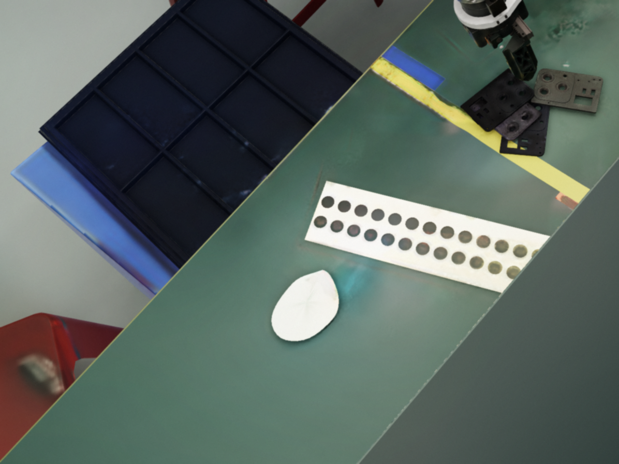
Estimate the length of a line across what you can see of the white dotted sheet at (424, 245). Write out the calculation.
Physical span ≈ 7.7 cm
Edge pixels: (419, 270), (434, 207)
Apparent span = √((434 − 419)² + (270 − 207)²) = 65 px
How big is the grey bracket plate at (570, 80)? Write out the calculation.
Physical span ≈ 7.5 cm
Edge pixels: (534, 84), (600, 95)
Apparent span = √((600 − 534)² + (95 − 84)²) = 67 px
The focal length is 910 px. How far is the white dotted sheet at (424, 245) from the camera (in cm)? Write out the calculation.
Depth = focal length × physical span / apparent span = 910 × 7.7 / 65 = 107.8 cm
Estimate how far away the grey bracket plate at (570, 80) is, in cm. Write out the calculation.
Depth = focal length × physical span / apparent span = 910 × 7.5 / 67 = 101.9 cm
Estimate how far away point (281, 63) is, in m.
1.412
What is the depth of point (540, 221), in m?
1.017
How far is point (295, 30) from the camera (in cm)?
141.9
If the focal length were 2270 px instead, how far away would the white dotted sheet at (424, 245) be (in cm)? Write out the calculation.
Depth = focal length × physical span / apparent span = 2270 × 7.7 / 65 = 268.9 cm
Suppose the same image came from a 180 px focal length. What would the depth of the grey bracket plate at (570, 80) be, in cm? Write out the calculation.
Depth = focal length × physical span / apparent span = 180 × 7.5 / 67 = 20.1 cm
